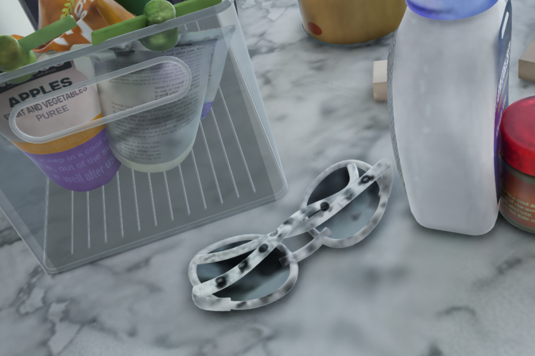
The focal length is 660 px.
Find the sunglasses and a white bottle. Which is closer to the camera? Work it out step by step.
Sunglasses: at (243, 284), depth ≈ 32.7 cm
White bottle: at (457, 149), depth ≈ 28.5 cm
Compare the depths: 28.5 < 32.7
Answer: white bottle
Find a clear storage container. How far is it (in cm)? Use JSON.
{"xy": [98, 202], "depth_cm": 34.4}
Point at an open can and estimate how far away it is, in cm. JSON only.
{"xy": [343, 11], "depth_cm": 45.7}
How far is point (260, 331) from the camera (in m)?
0.312
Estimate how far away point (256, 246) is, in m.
0.323
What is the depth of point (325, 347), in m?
0.299
